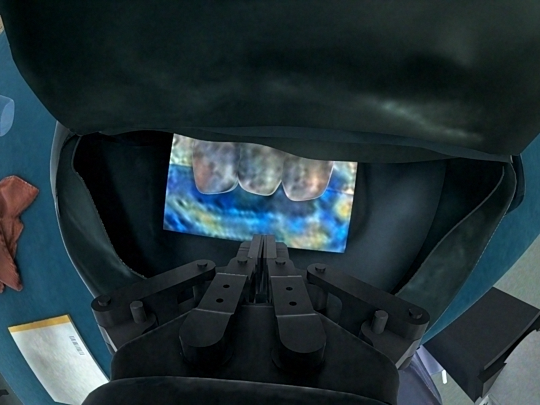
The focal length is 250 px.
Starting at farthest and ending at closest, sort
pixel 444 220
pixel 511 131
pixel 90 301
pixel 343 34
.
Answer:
1. pixel 90 301
2. pixel 444 220
3. pixel 511 131
4. pixel 343 34

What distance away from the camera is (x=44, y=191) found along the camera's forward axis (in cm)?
18.8

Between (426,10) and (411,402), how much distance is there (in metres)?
0.43

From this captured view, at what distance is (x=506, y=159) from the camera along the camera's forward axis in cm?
10.7

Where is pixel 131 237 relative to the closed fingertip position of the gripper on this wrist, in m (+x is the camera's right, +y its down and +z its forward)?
(-0.108, -0.003, 0.026)

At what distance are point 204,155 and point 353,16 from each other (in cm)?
11.1

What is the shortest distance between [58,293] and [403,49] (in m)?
0.35

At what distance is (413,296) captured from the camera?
0.13 metres

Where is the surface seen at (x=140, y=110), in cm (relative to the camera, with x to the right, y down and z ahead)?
(-5.6, -4.0, 9.3)

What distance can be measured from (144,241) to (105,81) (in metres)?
0.13

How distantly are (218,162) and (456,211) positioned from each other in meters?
0.19

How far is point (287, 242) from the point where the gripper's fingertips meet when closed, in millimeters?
17

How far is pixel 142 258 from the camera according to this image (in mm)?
180

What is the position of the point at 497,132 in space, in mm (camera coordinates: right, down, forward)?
(121, -37, 89)

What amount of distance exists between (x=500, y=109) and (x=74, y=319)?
39.3cm

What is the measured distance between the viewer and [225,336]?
59 millimetres

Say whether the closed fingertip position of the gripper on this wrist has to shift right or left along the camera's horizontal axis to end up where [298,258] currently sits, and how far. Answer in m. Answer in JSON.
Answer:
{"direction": "right", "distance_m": 0.024}

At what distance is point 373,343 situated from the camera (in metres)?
0.07

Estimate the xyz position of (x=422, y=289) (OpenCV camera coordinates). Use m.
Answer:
(0.097, 0.055, 0.130)

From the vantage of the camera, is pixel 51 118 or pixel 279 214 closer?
pixel 279 214

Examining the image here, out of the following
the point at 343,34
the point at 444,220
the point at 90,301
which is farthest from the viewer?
the point at 90,301

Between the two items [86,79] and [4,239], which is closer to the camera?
[86,79]

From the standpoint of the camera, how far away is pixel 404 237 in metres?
0.18

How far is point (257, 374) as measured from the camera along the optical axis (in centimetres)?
5.3

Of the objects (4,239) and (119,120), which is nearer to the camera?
(119,120)

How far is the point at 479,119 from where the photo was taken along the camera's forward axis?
0.280 feet

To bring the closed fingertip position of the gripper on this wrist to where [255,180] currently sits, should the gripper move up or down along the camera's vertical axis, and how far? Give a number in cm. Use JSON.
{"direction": "up", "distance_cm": 4.4}
